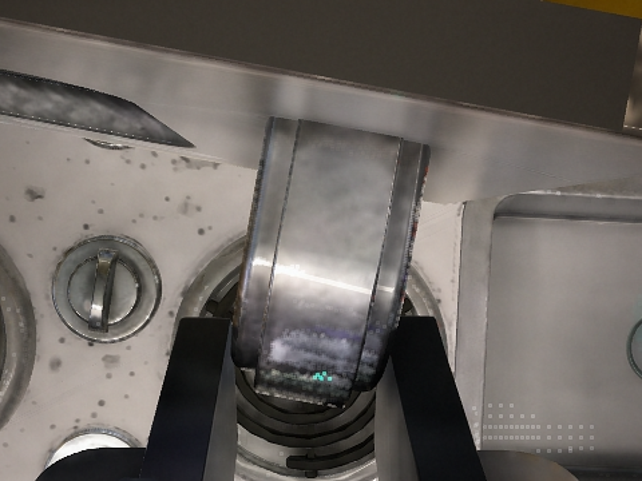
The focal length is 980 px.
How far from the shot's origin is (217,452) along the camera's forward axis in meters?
0.112

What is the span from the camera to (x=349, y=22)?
0.075 meters

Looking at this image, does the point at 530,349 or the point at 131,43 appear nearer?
the point at 131,43

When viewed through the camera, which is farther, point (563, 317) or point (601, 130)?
point (563, 317)

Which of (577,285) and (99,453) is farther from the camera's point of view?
(577,285)

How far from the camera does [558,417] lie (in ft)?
1.820

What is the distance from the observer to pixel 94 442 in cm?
47.9

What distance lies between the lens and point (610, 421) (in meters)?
0.555

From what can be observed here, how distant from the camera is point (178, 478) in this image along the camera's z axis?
9.9 centimetres

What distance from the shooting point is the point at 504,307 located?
553mm

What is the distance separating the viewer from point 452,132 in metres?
0.094

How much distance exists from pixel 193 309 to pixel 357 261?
1.222ft

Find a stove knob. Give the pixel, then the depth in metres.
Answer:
[106, 301], 0.466 metres

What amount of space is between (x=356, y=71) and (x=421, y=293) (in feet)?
1.323

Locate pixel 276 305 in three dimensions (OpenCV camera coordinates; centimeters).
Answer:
(-0.5, 0.7, 10.8)

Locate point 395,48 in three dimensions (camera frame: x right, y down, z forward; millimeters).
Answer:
(6, -15, 76)
